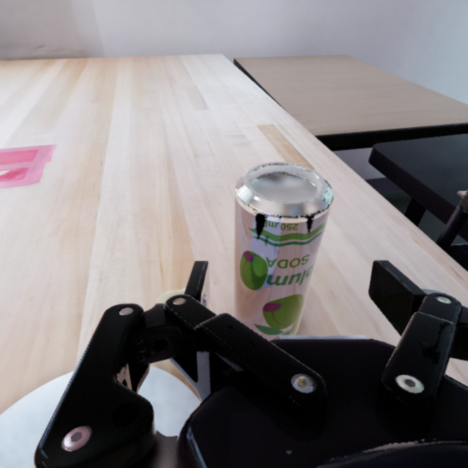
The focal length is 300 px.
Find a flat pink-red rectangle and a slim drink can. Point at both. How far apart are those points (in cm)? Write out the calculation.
Flat pink-red rectangle: at (25, 161), depth ≈ 45.4 cm
Slim drink can: at (267, 213), depth ≈ 14.6 cm
Difference across the image ≈ 34.5 cm
Depth difference = 45.4 - 14.6 = 30.8 cm
Distance = √(difference across the image² + depth difference²) = √(34.5² + 30.8²) = 46.2 cm
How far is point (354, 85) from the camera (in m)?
0.852
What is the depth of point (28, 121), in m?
0.583
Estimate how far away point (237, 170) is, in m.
0.447
